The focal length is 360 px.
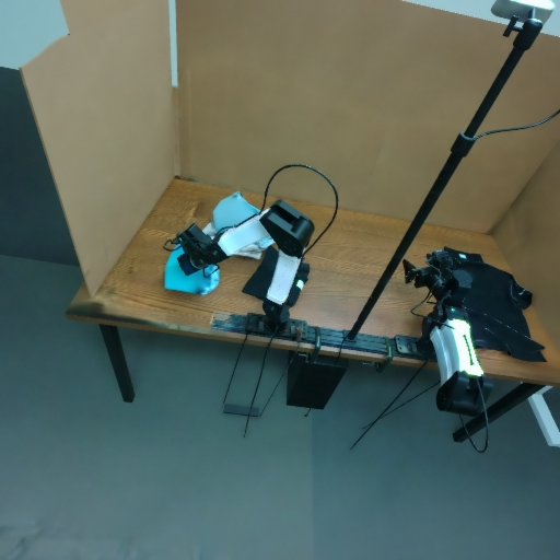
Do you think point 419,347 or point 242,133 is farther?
point 242,133

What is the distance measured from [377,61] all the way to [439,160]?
1.615 feet

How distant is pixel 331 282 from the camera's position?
54.27 inches

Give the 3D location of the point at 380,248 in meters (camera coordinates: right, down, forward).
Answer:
(0.435, -0.135, 1.571)

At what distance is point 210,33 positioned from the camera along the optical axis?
4.162 ft

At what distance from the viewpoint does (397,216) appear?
175.0 centimetres

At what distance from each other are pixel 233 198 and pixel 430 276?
2.702 feet

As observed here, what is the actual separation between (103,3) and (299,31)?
0.650m

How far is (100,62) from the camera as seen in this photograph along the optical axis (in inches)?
35.77

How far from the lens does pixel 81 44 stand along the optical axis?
0.823 m

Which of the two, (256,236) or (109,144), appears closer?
(256,236)

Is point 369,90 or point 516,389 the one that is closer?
point 369,90

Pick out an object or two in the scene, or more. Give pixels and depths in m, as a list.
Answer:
- cardboard panel (119, 151): 1.111 m

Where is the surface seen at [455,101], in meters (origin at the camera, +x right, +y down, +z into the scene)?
(0.669, -0.682, 1.379)

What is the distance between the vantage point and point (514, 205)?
165.7 cm

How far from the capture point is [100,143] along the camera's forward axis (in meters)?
0.992

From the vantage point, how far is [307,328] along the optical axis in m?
1.185

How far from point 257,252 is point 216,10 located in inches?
32.79
